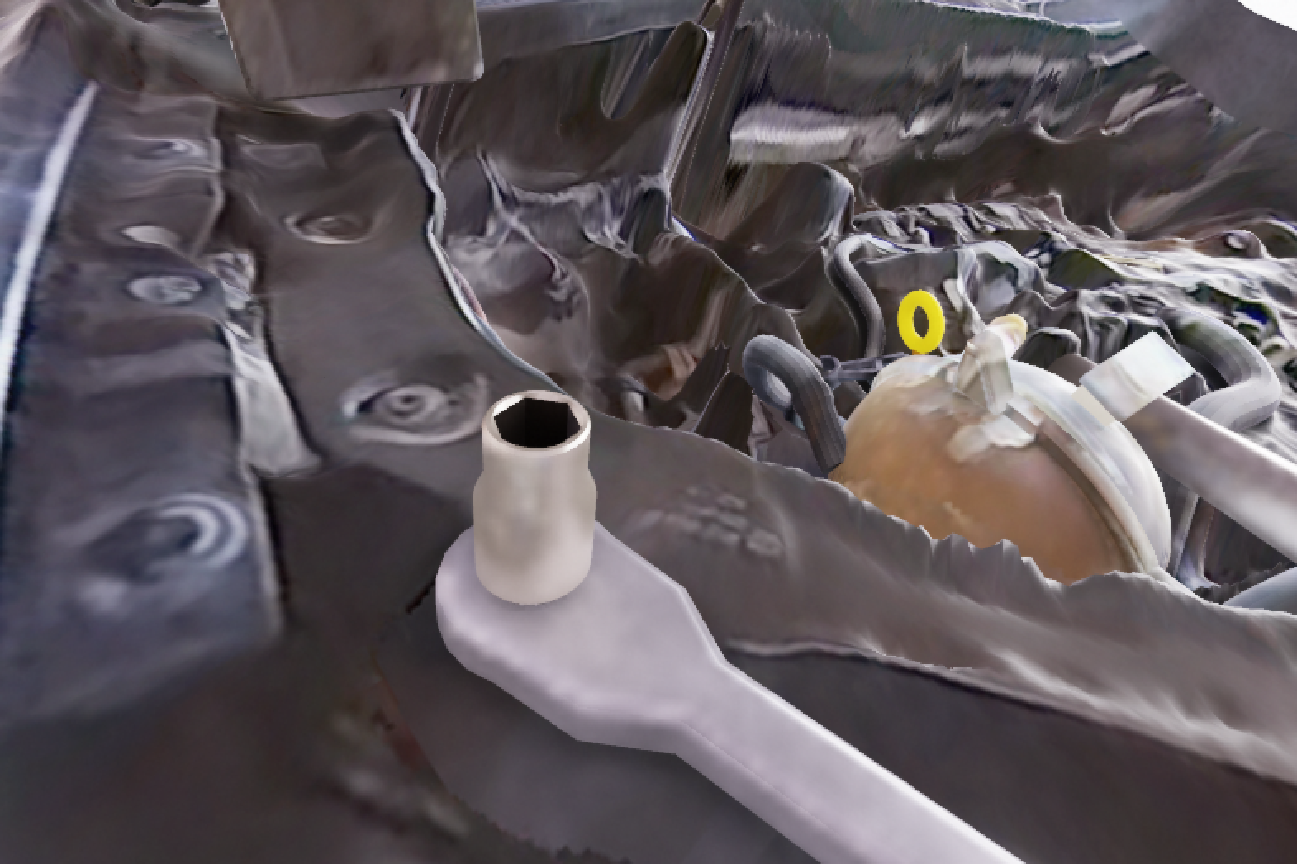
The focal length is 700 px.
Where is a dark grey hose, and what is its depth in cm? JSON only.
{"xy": [805, 405], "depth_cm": 33.7}
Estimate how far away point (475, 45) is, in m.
0.34
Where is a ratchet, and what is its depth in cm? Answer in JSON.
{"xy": [623, 668], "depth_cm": 12.2}
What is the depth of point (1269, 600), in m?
0.31
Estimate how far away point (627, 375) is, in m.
0.54
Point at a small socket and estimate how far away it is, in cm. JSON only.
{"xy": [549, 529], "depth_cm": 11.9}
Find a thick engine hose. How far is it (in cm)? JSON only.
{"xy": [1239, 370], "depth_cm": 47.1}
